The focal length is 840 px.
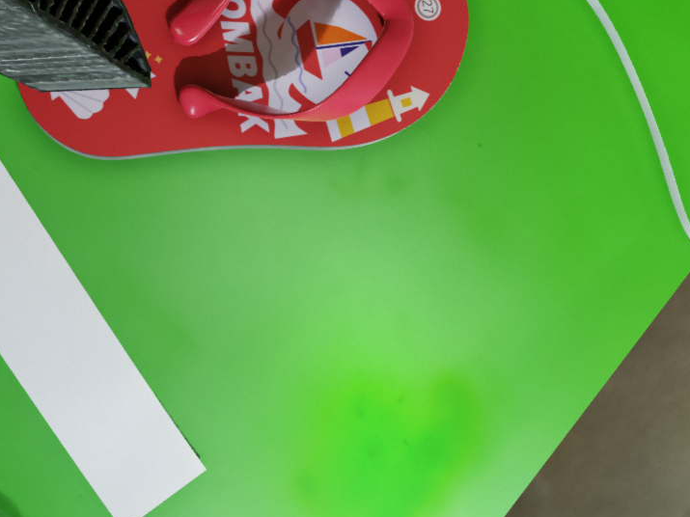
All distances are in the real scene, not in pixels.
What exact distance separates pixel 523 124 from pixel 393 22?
95mm

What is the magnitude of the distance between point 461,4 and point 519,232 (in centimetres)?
10.3

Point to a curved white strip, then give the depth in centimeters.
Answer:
(664, 154), 38.9 centimeters

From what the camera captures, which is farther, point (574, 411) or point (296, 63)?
point (574, 411)

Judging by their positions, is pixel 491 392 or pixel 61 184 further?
pixel 491 392

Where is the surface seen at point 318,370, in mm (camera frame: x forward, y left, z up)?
(345, 11, -46)

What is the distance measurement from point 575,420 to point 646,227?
0.321ft

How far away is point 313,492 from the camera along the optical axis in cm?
34.3

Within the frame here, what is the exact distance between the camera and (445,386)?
36.1 centimetres

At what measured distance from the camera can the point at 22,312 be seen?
1.023ft

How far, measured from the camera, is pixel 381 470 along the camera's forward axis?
352 mm

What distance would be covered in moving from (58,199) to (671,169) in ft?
0.888

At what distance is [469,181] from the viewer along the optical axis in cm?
36.5

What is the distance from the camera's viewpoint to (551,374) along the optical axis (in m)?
0.376

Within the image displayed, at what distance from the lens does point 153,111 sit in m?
0.312

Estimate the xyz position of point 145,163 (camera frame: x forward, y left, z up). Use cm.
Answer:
(32.6, 7.6, 3.6)

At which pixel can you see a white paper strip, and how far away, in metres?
[114, 415], 0.320 metres

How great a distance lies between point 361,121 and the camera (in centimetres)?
33.0
